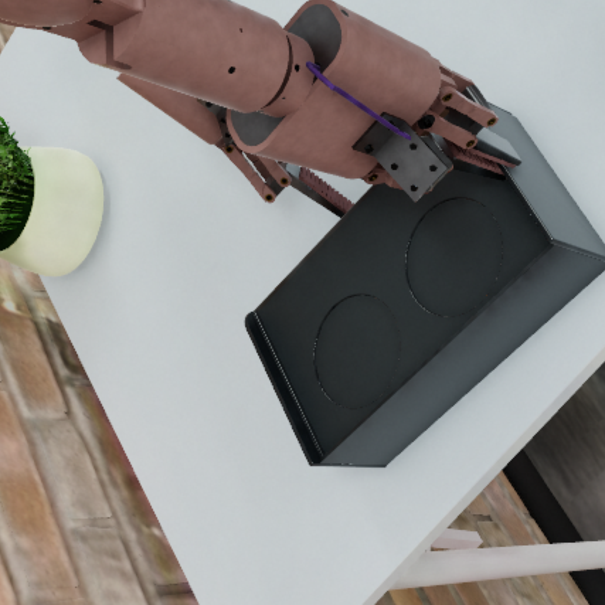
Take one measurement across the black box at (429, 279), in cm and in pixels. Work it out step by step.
True size ≈ 26.0 cm
Edge pixels: (284, 410), (553, 170)
Size in pixels = sqrt((553 - 284)^2 + (410 - 170)^2) = 361 px
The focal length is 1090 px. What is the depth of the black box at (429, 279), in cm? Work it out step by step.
Distance = focal length * true size / size in pixels = 1090 * 26.0 / 361 = 78.5 cm
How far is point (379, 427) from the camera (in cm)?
76.4
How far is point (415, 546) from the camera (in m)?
0.800
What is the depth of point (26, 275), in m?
1.157
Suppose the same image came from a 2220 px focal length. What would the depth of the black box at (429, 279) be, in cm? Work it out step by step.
Distance = focal length * true size / size in pixels = 2220 * 26.0 / 361 = 159.9 cm
